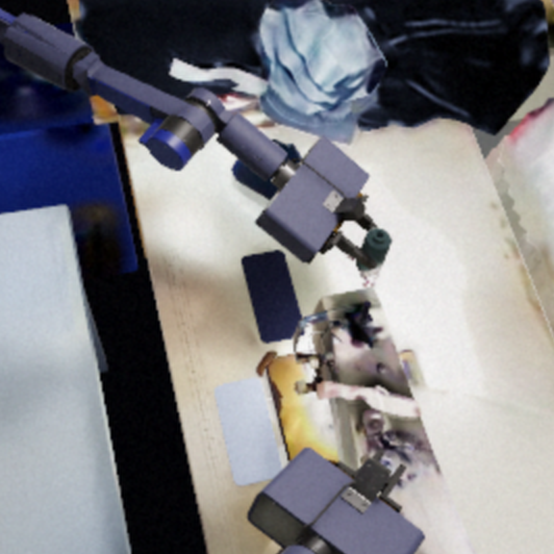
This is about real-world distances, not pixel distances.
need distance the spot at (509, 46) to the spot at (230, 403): 0.82 metres
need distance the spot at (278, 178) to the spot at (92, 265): 1.09 metres
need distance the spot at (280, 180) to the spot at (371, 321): 0.22 metres
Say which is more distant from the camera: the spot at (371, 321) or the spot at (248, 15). the spot at (248, 15)
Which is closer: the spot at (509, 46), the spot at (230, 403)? the spot at (230, 403)
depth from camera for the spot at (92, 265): 2.19 metres
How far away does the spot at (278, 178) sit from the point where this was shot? 1.19 metres
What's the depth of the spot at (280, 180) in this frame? 1.19 metres
